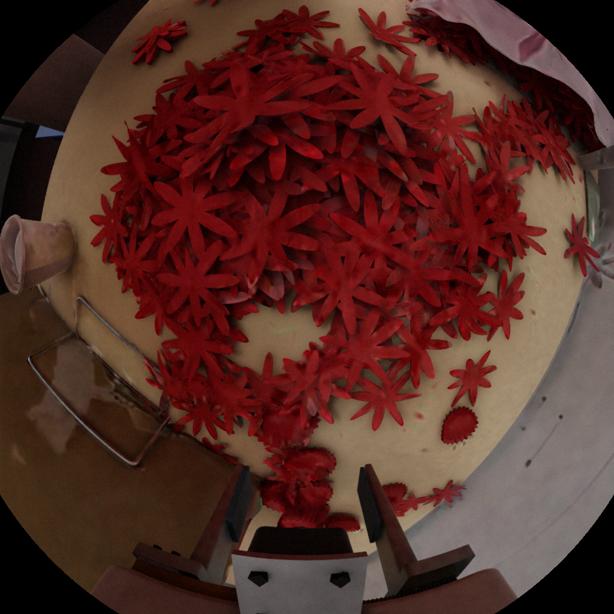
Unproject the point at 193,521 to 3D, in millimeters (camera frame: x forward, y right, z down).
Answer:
(131, -91, 172)

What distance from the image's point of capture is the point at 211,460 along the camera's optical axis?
198 mm

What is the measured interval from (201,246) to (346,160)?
0.333 ft

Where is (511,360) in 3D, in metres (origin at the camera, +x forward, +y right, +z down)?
(0.174, 0.192, 0.050)

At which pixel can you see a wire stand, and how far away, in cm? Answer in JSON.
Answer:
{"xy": [118, 376], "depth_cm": 19.1}

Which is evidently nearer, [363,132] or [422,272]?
[363,132]

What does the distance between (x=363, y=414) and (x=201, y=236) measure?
17.8 centimetres

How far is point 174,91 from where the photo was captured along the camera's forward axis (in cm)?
12.9

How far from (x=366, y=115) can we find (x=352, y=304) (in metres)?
0.111

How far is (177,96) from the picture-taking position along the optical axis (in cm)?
11.6

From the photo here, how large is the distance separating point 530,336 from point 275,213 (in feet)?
0.811

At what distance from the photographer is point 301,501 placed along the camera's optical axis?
199 mm

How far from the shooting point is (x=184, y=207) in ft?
0.418

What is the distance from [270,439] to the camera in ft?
0.633

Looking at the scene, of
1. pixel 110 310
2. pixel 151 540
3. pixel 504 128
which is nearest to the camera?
pixel 151 540

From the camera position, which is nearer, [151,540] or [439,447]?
[151,540]

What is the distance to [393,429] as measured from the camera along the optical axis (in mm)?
193

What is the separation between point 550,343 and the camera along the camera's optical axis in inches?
6.61

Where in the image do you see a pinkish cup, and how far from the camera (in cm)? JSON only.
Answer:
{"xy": [52, 255], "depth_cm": 13.7}
